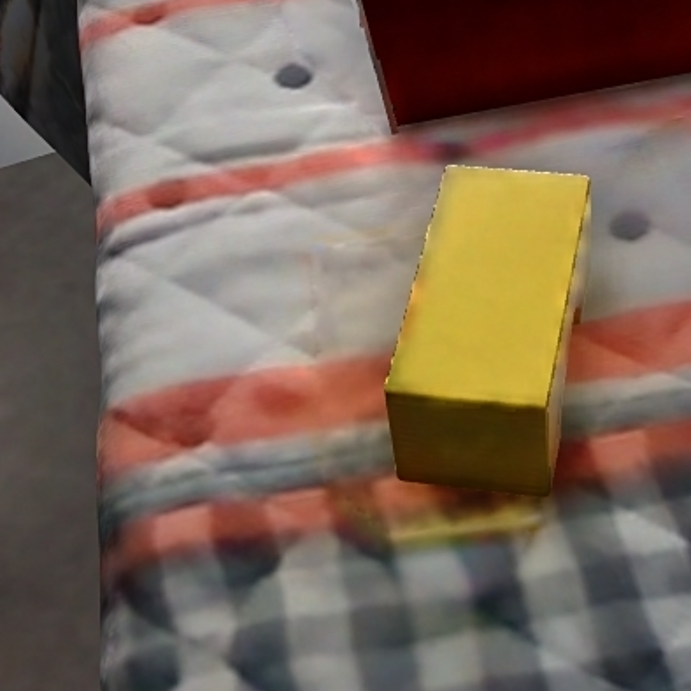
<question>How far back from the lens is the yellow block at (530, 263)?</question>
<answer>~0.31 metres.</answer>
<question>What distance is pixel (602, 18) from the camera at?</question>
<answer>~0.36 metres.</answer>
<question>Pixel (607, 49) or pixel (574, 223), farther from camera?</question>
<answer>Pixel (607, 49).</answer>
<question>Which of the two, pixel (593, 30) or pixel (539, 244), is further from the camera?</question>
<answer>Pixel (593, 30).</answer>
<question>Please report the distance between the lens and pixel (546, 7).</question>
<answer>~0.36 metres.</answer>
<question>the camera and pixel (583, 227) less than 0.6 metres apart?</question>
<answer>Yes.</answer>
